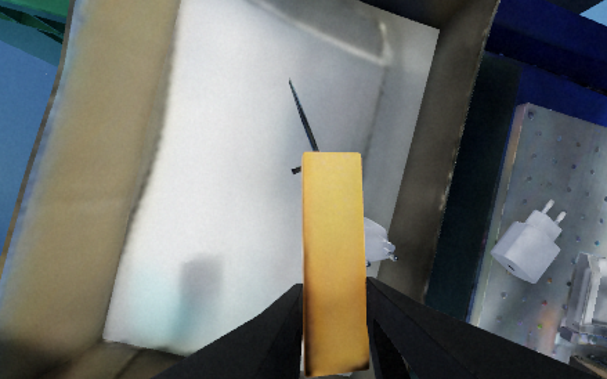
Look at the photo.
**How far would I have to move to get from the white charger plug at <527, 248> to the spot at pixel <375, 0> in a straight line? Give it in centimeters. Leave out the unit.**
27.0

**Which object has the greater depth, the orange block at <342, 278> or the white charger plug at <527, 248>?**
white charger plug

**From where this photo was taken, how far away is the spot at pixel <479, 302>? Give it in centimeters. Leave out the unit.**
23.7

